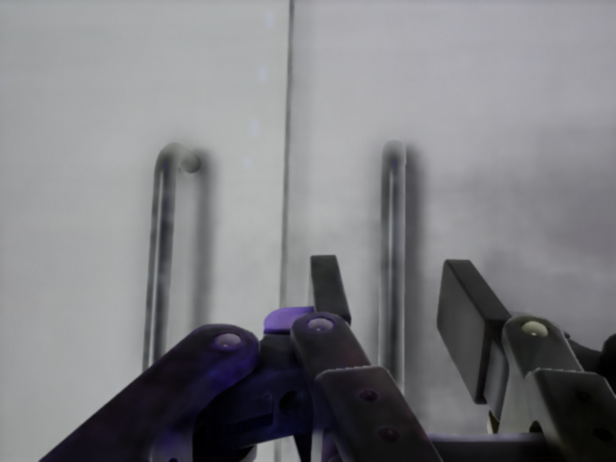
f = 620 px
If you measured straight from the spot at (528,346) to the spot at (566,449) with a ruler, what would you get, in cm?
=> 3.5 cm
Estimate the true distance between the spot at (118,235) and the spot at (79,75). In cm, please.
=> 7.1 cm
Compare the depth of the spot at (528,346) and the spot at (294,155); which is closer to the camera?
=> the spot at (528,346)
